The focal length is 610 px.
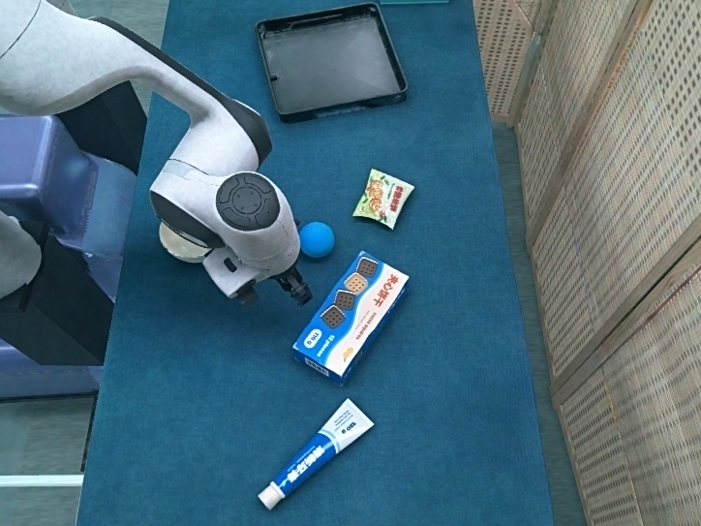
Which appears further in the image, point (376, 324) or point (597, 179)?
point (597, 179)

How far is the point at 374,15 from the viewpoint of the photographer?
1.408 meters

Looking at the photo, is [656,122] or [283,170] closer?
[656,122]

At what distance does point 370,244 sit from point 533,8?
105.2 cm

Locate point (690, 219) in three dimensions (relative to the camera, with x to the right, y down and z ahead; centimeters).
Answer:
(55.7, -7.1, 96.3)

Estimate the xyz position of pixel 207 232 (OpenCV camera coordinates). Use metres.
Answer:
(-0.169, -0.037, 0.742)

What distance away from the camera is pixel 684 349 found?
101.1 cm

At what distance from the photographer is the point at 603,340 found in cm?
132.5

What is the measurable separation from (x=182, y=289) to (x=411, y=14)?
0.831 metres

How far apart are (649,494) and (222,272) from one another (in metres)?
0.959

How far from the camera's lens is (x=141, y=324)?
1078 mm

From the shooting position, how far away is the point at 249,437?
98.3 cm

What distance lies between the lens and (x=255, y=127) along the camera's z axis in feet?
2.524

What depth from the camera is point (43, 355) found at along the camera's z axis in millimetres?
1345

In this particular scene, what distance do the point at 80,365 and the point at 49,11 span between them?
0.978 meters

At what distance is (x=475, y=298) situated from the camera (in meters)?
1.085

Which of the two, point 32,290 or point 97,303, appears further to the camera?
point 97,303
